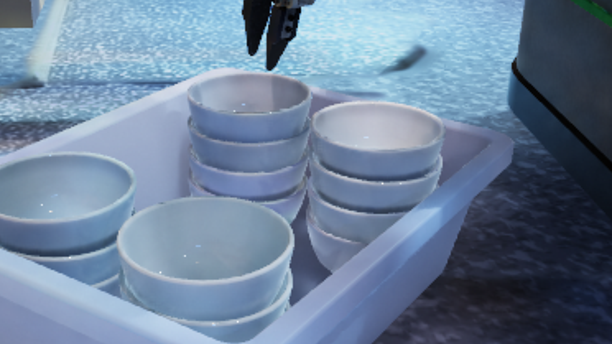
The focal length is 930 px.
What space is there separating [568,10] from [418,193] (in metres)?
0.303

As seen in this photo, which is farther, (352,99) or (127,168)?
(352,99)

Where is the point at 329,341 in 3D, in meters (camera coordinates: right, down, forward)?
(0.016, 0.115, 0.625)

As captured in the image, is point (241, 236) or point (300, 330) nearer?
point (300, 330)

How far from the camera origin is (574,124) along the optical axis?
3.024 ft

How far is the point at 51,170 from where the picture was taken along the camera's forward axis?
69.8 centimetres

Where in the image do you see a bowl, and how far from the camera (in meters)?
[264, 94], 0.887 meters

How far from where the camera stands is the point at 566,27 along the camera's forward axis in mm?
937

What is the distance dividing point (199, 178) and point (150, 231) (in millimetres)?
216

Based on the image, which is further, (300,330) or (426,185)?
(426,185)

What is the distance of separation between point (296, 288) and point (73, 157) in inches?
8.82

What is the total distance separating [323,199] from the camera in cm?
77.6

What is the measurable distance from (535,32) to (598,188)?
227mm

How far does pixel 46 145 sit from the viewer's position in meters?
0.744

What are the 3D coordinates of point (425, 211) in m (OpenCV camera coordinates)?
(0.085, 0.028, 0.666)

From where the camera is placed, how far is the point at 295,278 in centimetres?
80.9

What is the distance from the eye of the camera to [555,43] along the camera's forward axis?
3.169 ft

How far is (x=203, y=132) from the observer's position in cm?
81.7
